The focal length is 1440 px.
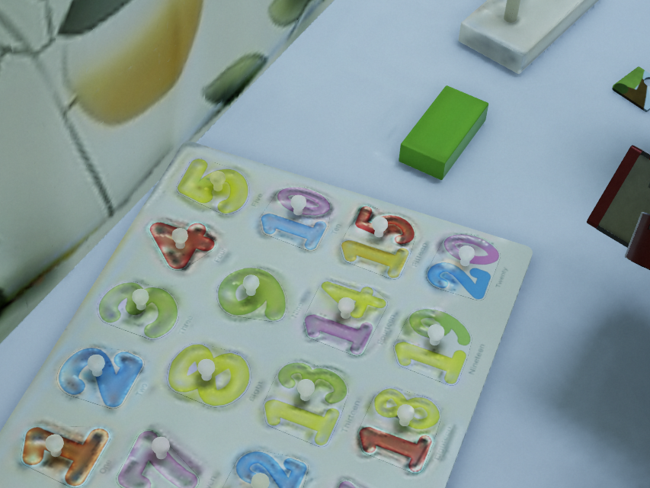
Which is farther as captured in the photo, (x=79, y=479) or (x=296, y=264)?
(x=296, y=264)

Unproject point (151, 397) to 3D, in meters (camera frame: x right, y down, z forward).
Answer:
(-0.088, 0.078, 0.727)

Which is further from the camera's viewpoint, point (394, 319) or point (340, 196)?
point (340, 196)

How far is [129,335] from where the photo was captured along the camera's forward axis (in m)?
0.75

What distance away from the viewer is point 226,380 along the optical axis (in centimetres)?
73.5

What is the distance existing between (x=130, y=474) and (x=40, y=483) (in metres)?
0.04

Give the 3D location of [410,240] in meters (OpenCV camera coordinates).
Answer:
(0.048, -0.002, 0.803)

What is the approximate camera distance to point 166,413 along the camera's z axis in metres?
0.72

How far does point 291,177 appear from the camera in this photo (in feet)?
2.72

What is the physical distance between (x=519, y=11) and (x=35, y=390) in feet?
1.31

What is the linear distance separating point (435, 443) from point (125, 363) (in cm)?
16.4

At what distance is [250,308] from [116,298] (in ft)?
0.23

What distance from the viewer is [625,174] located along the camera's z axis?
0.67 metres

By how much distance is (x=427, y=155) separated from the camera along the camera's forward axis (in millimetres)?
834

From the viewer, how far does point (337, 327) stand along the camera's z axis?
2.496 ft

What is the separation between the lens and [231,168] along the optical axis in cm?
83.2

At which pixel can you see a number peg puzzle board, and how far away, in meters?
(229, 428), 0.717 meters

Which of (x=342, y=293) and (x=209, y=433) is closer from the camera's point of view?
(x=209, y=433)

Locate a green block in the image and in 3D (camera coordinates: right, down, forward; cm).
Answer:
(446, 126), at (7.2, -7.0, 85.0)
